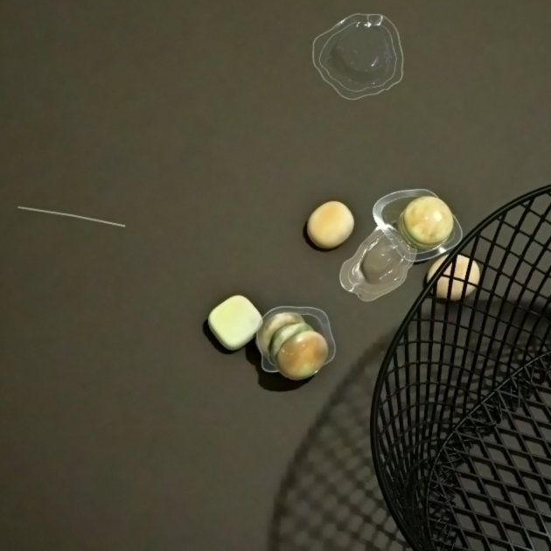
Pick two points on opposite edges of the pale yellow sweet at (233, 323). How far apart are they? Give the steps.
Real span ≈ 2.3 cm
Endpoints: (216, 336), (255, 307)
Span in the image = √((255 − 216)² + (336 − 307)²) = 49 px
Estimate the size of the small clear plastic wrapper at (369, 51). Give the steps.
Real span ≈ 4.8 cm
Endpoints: (325, 81), (398, 32)
Span in the image = √((398 − 325)² + (81 − 32)²) = 88 px
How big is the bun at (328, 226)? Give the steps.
Real span ≈ 2.4 cm
Endpoints: (313, 242), (347, 208)
Span in the image = √((347 − 313)² + (242 − 208)²) = 48 px
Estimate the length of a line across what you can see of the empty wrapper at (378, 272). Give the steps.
Real span ≈ 2.6 cm
Endpoints: (356, 252), (395, 288)
Span in the image = √((395 − 356)² + (288 − 252)²) = 53 px
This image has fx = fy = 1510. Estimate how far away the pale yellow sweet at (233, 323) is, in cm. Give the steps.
Distance = focal length × real span ÷ span in the image = 1510 × 2.3 ÷ 49 = 70.9 cm
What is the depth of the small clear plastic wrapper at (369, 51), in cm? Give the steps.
Distance = focal length × real span ÷ span in the image = 1510 × 4.8 ÷ 88 = 82.4 cm
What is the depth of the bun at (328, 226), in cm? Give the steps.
Distance = focal length × real span ÷ span in the image = 1510 × 2.4 ÷ 48 = 75.5 cm
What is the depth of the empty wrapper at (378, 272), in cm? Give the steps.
Distance = focal length × real span ÷ span in the image = 1510 × 2.6 ÷ 53 = 74.1 cm
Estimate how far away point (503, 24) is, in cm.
80.5
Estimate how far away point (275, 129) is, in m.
0.777
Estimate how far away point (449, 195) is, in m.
0.754
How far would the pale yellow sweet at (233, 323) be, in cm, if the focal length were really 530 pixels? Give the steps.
Distance = focal length × real span ÷ span in the image = 530 × 2.3 ÷ 49 = 24.9 cm
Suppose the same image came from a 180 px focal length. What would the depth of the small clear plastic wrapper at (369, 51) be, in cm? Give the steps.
Distance = focal length × real span ÷ span in the image = 180 × 4.8 ÷ 88 = 9.8 cm
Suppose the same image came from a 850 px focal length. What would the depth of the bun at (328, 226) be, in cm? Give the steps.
Distance = focal length × real span ÷ span in the image = 850 × 2.4 ÷ 48 = 42.5 cm
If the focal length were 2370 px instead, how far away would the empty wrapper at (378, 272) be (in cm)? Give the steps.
Distance = focal length × real span ÷ span in the image = 2370 × 2.6 ÷ 53 = 116.3 cm
